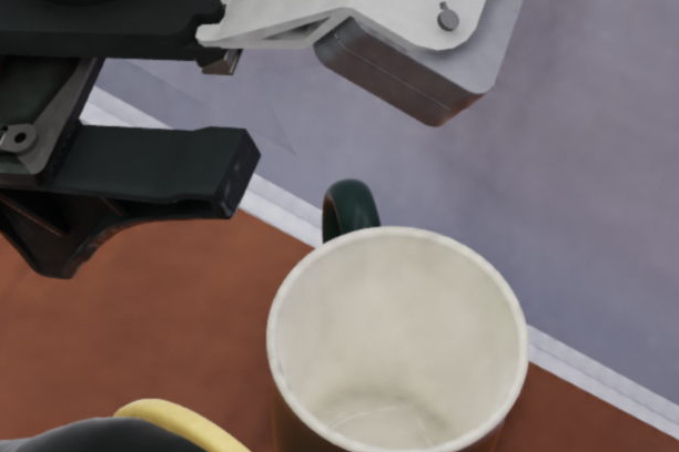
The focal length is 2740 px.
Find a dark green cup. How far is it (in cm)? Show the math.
Position in the image: (354, 407)
Endpoints: (266, 334), (528, 334)
Size in the image = 528 − 266 = 262 px
Real size ≈ 8.6 cm
Depth = focal length × real size ÷ size in the image = 2740 × 8.6 ÷ 262 = 89.9 cm
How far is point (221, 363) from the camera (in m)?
1.01
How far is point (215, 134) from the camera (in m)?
0.70
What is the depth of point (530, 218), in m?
1.03
